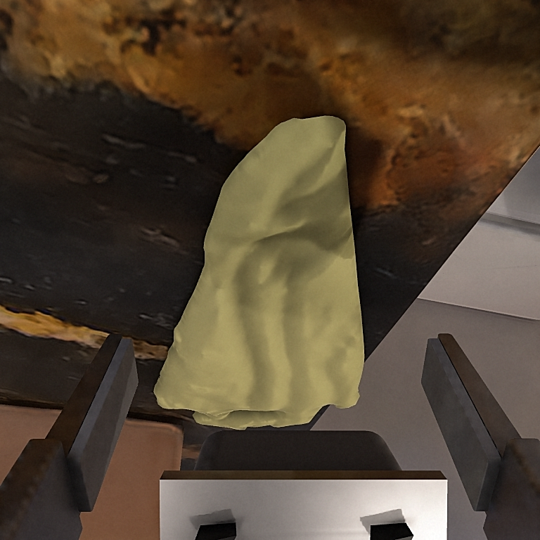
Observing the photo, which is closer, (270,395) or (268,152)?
(268,152)

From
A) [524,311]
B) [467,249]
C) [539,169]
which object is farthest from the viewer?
[524,311]

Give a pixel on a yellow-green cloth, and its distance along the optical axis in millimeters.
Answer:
(281, 276), 216 millimeters

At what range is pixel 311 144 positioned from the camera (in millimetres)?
169

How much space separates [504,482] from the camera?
4.39 inches

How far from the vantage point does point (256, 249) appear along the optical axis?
205 millimetres

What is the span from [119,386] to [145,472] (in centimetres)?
19.7

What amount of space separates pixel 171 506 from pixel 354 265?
0.590ft

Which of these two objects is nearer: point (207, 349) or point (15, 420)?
point (207, 349)

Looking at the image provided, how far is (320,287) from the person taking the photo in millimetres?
217

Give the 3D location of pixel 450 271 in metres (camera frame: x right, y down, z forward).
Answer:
(0.278, 0.002, 0.785)

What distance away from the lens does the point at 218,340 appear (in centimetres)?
24.7

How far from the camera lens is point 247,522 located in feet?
0.157

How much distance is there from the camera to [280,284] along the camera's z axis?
0.715ft

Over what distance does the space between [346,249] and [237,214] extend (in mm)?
49

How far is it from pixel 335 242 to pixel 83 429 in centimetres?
11.9

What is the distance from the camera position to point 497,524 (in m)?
0.115

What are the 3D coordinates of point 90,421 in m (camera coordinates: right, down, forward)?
(-0.043, 0.037, 0.123)
